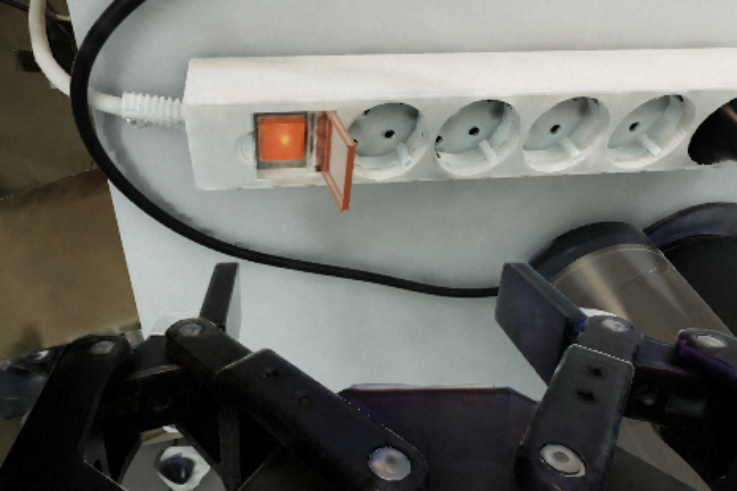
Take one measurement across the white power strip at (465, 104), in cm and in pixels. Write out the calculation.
Real size: about 5.9 cm
Endpoints: (465, 52), (467, 178)
Apparent size = sqrt((467 - 465)^2 + (178 - 52)^2) = 126 px
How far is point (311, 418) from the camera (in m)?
0.079
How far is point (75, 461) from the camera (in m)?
0.076
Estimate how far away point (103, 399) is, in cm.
9.3
